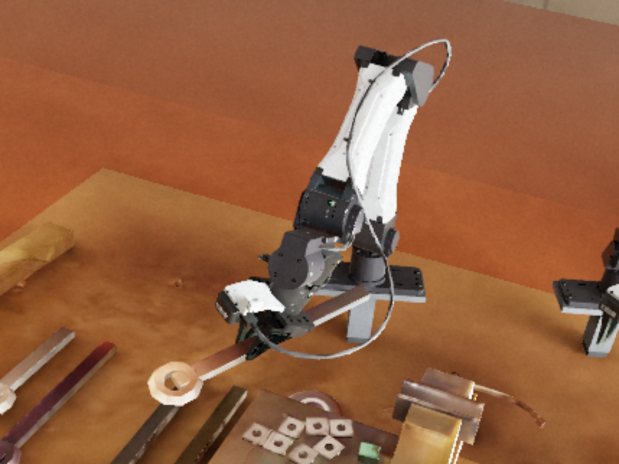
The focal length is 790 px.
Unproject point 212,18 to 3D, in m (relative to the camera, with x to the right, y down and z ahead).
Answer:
(-0.333, -0.754, 2.846)

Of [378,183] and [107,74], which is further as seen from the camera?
[107,74]

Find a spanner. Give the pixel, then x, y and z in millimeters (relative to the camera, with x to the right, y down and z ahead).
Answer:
(188, 384), at (-163, 209, 1102)

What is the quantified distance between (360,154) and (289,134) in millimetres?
1074

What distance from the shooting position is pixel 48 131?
203.3 cm

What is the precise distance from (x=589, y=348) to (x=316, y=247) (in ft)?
2.254

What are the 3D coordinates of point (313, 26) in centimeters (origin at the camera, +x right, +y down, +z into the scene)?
(2.2, -74.2, 288.1)

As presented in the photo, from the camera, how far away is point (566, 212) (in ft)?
6.266

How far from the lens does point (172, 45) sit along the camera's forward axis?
259.2 centimetres

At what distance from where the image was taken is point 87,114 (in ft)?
6.991

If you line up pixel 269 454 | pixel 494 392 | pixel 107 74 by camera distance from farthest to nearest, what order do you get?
pixel 107 74, pixel 494 392, pixel 269 454

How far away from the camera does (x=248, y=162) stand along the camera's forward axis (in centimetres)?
199.4

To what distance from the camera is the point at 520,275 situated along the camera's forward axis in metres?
1.669

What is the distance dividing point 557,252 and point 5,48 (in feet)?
5.617

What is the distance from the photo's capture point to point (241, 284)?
1091 millimetres

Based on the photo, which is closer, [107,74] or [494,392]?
[494,392]

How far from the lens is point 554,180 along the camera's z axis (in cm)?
204.5

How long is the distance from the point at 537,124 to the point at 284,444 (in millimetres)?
1574
